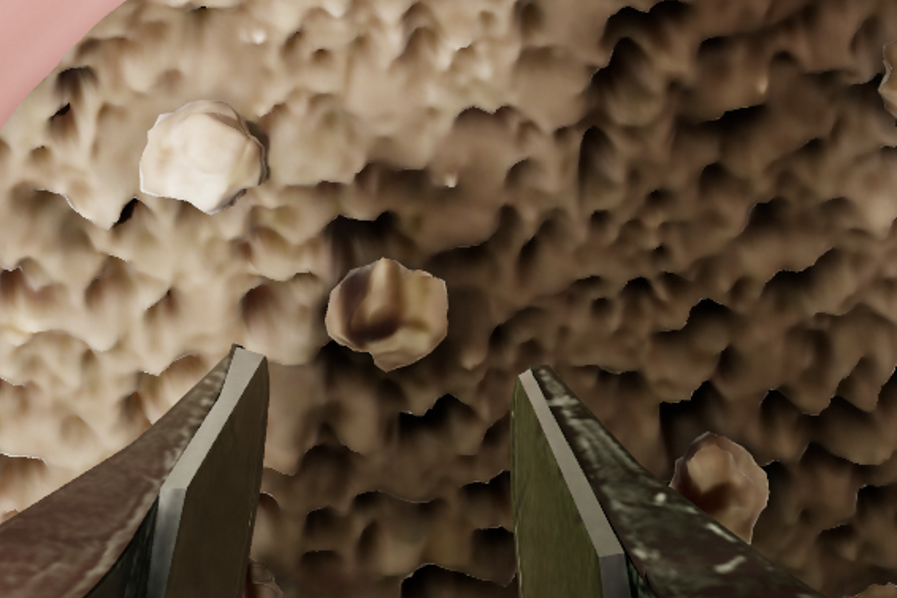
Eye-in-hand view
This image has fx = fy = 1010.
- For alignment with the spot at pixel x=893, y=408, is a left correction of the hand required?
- No.
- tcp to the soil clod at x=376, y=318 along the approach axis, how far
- Roughly 0.016m.
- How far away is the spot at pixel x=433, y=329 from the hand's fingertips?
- Roughly 0.026m.
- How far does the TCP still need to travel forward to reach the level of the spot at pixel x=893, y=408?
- Roughly 0.019m.
